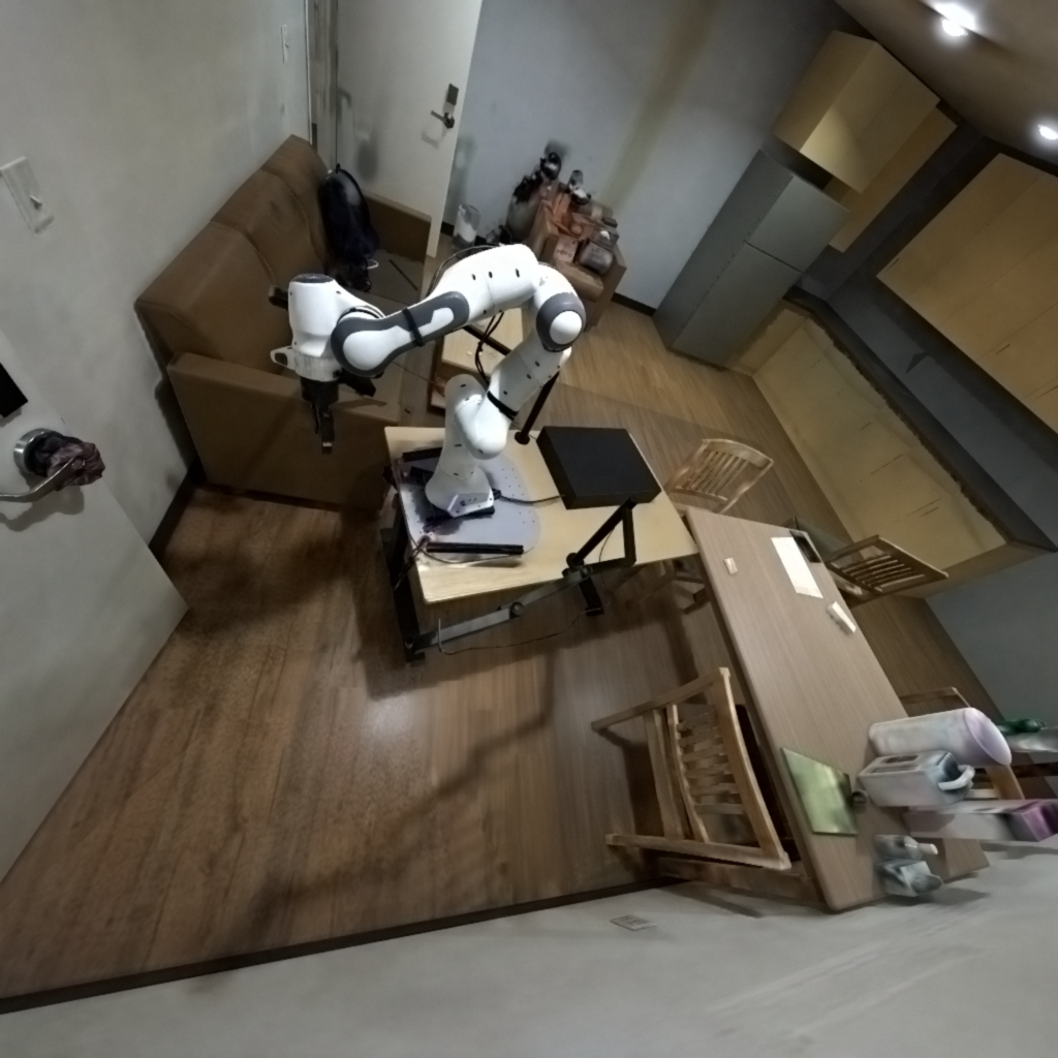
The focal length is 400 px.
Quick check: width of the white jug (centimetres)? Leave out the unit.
16.2
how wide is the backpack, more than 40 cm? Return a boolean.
false
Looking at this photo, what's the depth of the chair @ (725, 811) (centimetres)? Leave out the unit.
114.4
